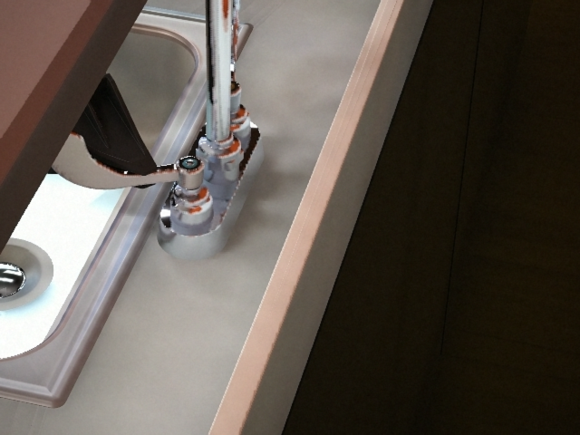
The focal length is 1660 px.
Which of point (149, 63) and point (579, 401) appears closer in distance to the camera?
point (149, 63)

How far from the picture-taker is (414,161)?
1.557 metres

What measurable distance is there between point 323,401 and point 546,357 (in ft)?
3.917

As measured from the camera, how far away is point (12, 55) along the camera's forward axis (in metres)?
0.511

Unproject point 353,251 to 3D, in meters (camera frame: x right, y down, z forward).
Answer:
(0.048, 0.026, 1.251)

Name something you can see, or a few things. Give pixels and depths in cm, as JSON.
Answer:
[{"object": "faucet handle", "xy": [90, 170], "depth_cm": 115.7}, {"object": "faucet spout", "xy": [214, 45], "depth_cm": 116.2}]

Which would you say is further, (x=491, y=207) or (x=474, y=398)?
(x=491, y=207)

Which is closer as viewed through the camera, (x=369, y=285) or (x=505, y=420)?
(x=369, y=285)

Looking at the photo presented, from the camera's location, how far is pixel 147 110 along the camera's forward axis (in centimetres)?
148.3

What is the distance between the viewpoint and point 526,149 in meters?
2.760

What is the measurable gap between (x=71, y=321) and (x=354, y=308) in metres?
0.266

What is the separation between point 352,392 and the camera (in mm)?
1406

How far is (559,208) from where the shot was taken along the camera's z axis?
2.639 metres

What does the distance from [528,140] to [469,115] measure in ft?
2.274

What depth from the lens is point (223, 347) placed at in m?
1.131

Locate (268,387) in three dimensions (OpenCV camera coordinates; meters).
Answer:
(-0.013, 0.102, 0.993)

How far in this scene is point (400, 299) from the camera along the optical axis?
1654mm

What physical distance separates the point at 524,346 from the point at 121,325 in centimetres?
133.0
